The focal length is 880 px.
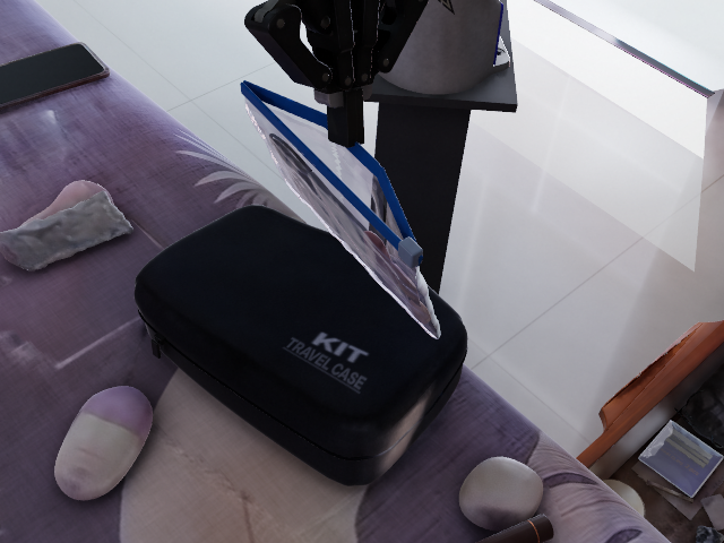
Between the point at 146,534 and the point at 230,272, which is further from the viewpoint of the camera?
the point at 230,272

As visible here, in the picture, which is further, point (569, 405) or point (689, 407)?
point (569, 405)

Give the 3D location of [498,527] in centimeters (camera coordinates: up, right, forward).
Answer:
(-19.1, 10.2, 65.4)

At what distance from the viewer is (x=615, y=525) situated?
0.673 meters

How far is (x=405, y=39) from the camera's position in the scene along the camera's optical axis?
56.7 centimetres

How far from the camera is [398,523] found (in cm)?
66.4

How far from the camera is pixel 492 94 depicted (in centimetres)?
100.4

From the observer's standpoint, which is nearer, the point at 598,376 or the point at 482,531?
the point at 482,531

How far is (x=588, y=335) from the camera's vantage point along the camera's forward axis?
137.1 cm

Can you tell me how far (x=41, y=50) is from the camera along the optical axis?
1051 mm

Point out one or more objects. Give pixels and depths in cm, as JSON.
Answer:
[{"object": "black zip case", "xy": [325, 393], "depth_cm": 65.4}, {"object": "phone", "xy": [57, 77], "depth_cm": 100.4}, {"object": "black soft bag", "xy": [718, 420], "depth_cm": 108.2}, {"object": "clear zippered pouch", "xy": [291, 137], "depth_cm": 58.5}]

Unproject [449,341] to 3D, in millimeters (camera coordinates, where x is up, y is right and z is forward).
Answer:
(-55, 69, 695)

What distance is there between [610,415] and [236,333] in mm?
488

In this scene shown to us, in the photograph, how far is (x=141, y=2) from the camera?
1942 millimetres

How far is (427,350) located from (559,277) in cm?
81.9

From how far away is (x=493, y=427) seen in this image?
0.728 m

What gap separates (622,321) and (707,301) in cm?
15.8

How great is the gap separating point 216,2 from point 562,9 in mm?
784
